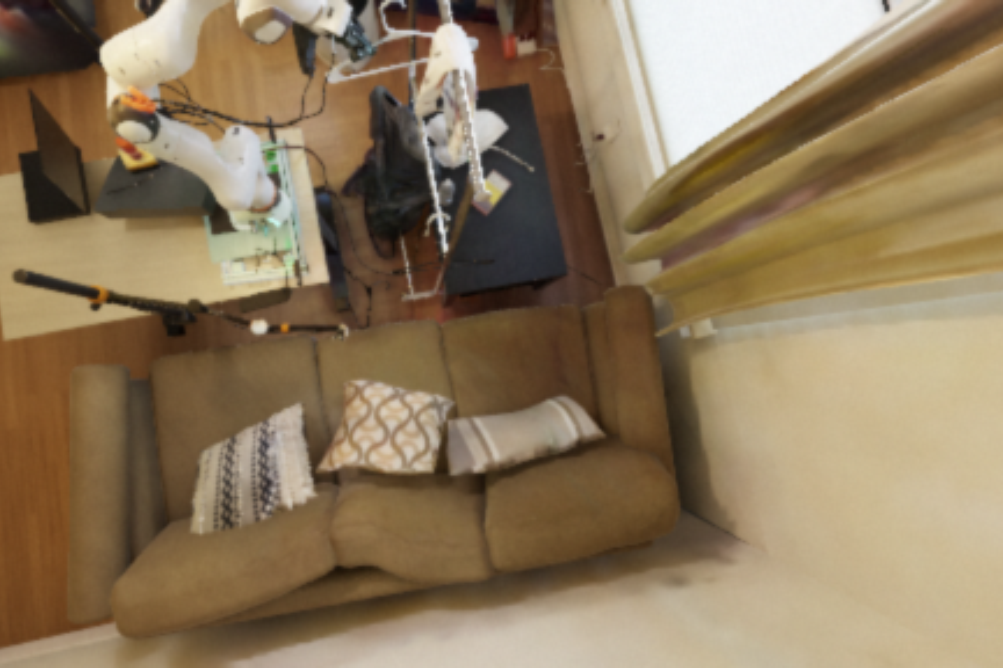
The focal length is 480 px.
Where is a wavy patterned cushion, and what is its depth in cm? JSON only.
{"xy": [379, 423], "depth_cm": 184.8}
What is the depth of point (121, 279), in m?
1.779
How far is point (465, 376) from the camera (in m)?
2.069
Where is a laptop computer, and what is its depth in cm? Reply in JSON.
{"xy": [61, 177], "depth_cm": 157.5}
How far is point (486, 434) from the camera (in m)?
1.877
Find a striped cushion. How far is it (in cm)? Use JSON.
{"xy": [535, 434], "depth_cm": 185.1}
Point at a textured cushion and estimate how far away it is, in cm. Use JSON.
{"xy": [244, 460], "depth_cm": 182.1}
